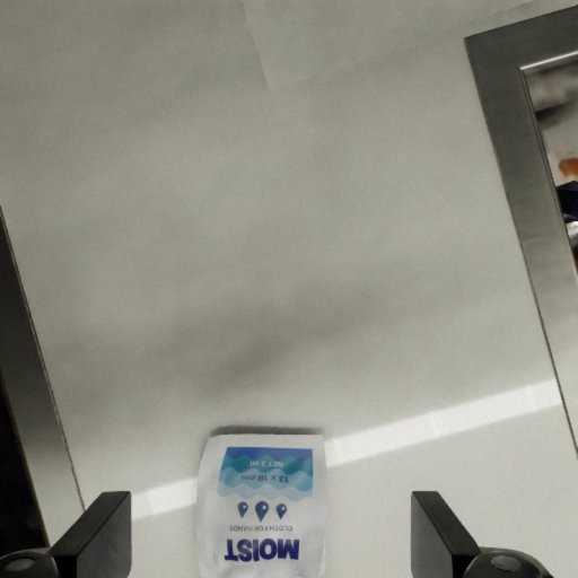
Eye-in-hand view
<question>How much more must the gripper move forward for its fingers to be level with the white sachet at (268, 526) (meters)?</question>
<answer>0.052 meters from the fingertips.</answer>
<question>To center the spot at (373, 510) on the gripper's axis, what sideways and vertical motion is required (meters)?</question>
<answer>Move 0.036 meters to the right and 0.021 meters down.</answer>
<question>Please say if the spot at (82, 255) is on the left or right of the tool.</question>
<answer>Left, no doubt.</answer>
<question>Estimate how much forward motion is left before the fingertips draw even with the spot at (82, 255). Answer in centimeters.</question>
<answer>Something like 6.0 centimeters.</answer>
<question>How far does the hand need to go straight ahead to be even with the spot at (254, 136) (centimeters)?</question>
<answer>5.9 centimeters ahead.</answer>
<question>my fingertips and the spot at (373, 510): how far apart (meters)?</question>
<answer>roughly 0.070 meters</answer>
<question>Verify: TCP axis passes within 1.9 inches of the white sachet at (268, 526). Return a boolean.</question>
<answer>true</answer>
